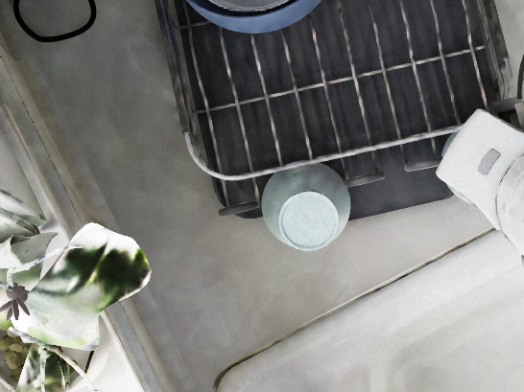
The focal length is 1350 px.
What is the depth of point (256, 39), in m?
1.399
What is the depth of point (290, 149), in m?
1.378
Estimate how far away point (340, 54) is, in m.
1.393
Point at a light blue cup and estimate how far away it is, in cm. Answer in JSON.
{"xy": [302, 195], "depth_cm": 121.5}
